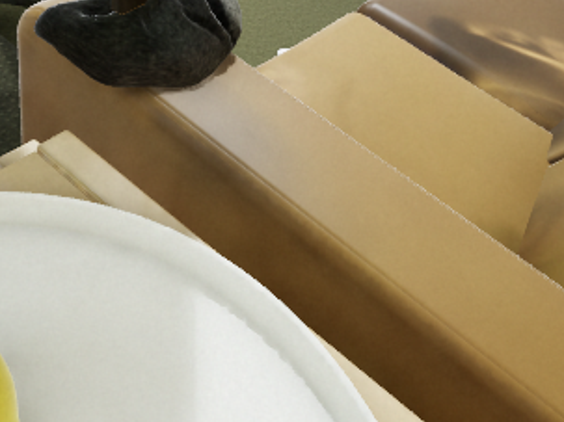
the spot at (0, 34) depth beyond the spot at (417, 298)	99.1 cm.
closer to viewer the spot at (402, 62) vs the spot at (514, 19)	The spot at (402, 62).
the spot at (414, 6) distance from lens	112.2 cm.
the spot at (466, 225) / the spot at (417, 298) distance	8.0 cm.
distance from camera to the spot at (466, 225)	35.0 cm.
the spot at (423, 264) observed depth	31.3 cm.
